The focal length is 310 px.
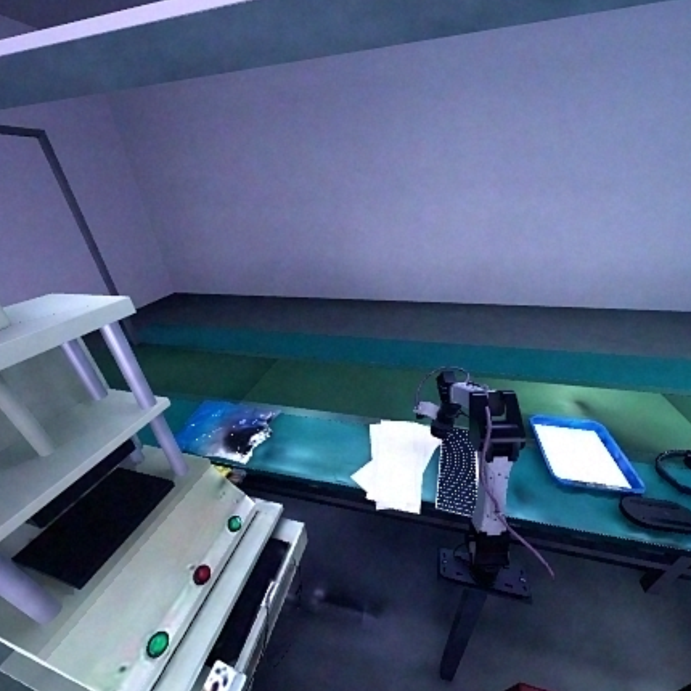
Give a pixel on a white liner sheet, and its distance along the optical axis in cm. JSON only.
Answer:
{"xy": [585, 458], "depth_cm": 98.3}

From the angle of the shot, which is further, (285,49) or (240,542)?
(240,542)

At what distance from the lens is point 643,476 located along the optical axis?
35.97 inches

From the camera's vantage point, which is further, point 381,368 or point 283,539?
point 381,368

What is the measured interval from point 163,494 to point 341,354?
1.10 m

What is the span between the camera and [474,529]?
65.1 centimetres

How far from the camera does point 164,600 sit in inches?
27.84

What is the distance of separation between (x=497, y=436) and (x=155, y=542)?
2.967ft

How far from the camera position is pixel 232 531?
90.5 centimetres

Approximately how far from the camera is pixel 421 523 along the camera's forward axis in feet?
5.06

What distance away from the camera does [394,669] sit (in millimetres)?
1021

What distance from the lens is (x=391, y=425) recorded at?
1181 mm

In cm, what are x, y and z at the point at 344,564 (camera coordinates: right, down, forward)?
(-0.1, 111.1, 137.1)

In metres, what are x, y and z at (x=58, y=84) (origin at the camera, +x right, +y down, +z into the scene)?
(-0.675, -0.589, 0.800)

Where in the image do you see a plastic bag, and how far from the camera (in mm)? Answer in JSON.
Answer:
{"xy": [203, 428], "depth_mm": 1192}

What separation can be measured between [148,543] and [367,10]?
1.21m

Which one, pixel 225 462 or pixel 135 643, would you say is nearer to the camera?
pixel 135 643

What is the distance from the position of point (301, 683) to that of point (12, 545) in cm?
106.4

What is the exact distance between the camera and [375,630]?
3.711 feet
